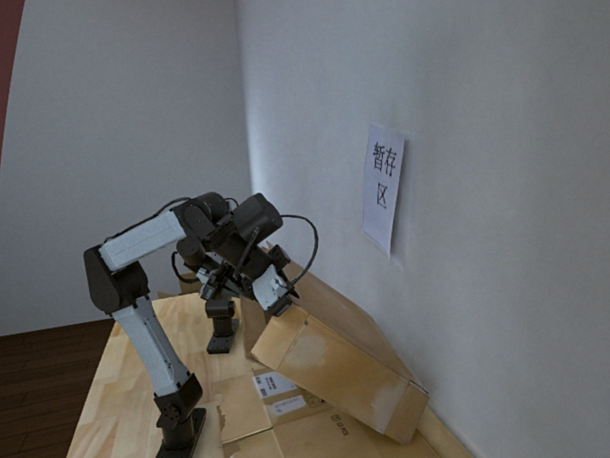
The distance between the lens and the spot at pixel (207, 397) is 102 cm.
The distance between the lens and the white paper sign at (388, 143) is 97 cm.
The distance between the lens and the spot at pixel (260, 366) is 114 cm.
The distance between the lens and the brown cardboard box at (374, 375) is 81 cm.
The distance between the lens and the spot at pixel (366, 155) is 110 cm.
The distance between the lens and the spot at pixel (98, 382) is 111 cm.
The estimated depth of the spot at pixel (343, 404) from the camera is 78 cm.
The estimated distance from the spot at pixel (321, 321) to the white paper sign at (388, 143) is 47 cm.
